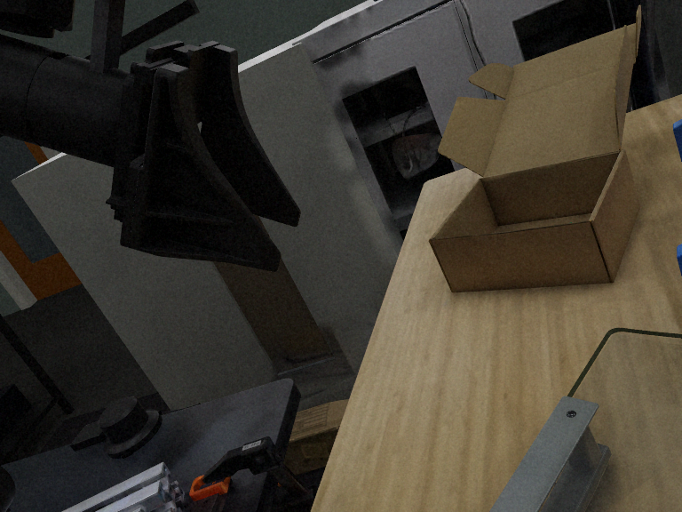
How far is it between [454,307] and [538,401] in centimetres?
18.7

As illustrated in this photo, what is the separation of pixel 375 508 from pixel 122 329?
1508 millimetres

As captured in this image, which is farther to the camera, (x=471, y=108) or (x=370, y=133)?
(x=370, y=133)

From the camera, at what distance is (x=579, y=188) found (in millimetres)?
675

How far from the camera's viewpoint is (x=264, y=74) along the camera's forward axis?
1.39m

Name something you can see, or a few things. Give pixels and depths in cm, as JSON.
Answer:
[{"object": "cardboard box", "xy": [565, 171], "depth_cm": 67.4}]

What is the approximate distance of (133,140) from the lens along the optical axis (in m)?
0.32

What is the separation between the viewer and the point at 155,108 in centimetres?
29.1

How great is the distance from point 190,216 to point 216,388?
1.61 meters

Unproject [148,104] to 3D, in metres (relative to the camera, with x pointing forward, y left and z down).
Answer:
(0.345, 0.111, -0.088)

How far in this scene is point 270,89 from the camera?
1.41 metres

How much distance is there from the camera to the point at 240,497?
59.7 cm

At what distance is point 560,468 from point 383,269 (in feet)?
4.11

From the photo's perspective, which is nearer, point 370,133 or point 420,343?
point 420,343

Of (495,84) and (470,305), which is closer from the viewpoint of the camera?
(470,305)

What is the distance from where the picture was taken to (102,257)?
66.24 inches

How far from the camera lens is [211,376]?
183.1 centimetres

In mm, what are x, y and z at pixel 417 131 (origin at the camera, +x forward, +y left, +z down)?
(1888, -243, -395)
